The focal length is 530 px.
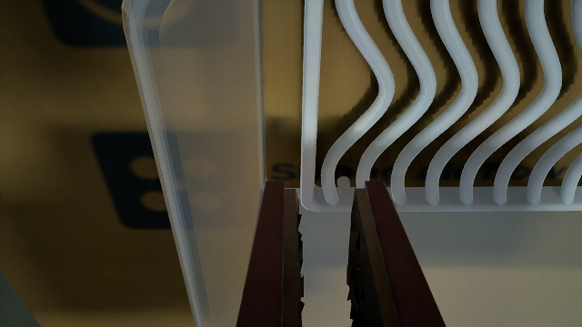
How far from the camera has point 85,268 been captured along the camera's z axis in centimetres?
19.8

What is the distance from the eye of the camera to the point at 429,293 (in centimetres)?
7.1

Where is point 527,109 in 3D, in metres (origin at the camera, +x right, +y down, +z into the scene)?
(0.058, -0.013, 0.129)

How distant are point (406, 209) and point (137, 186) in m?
0.082

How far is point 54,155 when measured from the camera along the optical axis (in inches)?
6.09

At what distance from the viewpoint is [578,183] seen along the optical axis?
166mm

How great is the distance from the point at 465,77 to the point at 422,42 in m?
0.015

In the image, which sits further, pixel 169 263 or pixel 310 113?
pixel 169 263

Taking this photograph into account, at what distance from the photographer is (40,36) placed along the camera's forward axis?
4.95 inches

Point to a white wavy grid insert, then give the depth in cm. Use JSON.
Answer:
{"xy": [459, 196], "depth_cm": 15.3}

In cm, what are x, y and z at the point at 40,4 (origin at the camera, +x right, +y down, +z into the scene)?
(-5.6, -3.6, 12.0)

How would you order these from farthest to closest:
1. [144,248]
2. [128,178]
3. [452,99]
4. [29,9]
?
[144,248], [128,178], [452,99], [29,9]

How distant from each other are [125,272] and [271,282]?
5.62 inches

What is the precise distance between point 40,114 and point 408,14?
99 mm

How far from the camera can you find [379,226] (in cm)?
8.4

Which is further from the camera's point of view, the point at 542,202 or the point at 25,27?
the point at 542,202

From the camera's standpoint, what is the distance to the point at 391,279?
73 millimetres

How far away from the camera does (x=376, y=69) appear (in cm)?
11.8
